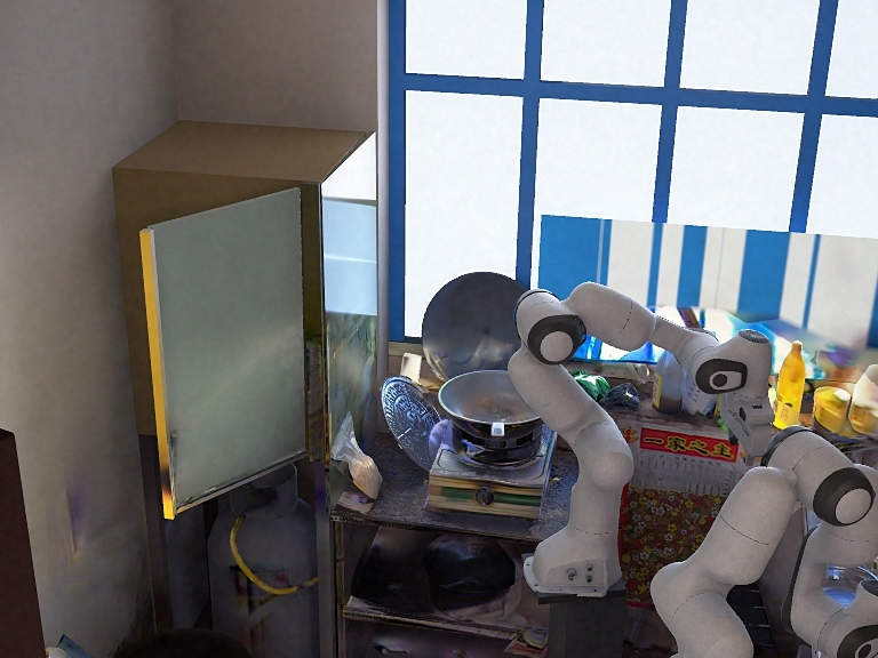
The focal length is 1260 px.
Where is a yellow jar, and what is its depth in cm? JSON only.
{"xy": [835, 416], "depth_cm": 329.0}
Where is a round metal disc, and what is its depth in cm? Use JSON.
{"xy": [417, 430], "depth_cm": 337.3}
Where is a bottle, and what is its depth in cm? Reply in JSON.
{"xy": [668, 387], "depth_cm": 335.9}
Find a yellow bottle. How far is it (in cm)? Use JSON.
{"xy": [791, 369], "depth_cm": 326.4}
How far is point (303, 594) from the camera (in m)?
3.355
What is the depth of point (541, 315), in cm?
255.6
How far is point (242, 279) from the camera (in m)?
2.774
